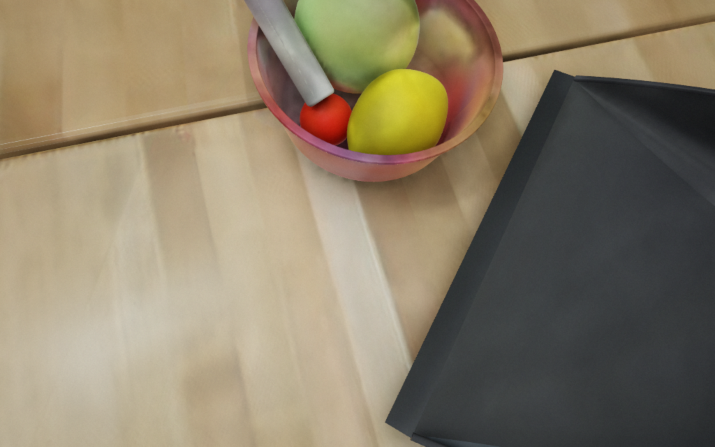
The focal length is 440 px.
Query: Which is at less depth: the spot at pixel (36,34) or the spot at pixel (330,364)?
Result: spot at pixel (330,364)
Query: From the camera, how far is the spot at pixel (589,230) (m)? Round it.
Result: 0.22
Query: Is the spot at pixel (614,369) more distant from the camera than 0.1 meters?
Result: Yes
Query: How far off is the spot at pixel (658,443) from whoever took this picture (m)? Round it.
Result: 0.19
Query: The spot at pixel (672,422) is how far from the camera (m)? Round it.
Result: 0.19
Query: Could you check if the spot at pixel (695,393) is closer to the camera than 0.4 meters?
Result: Yes
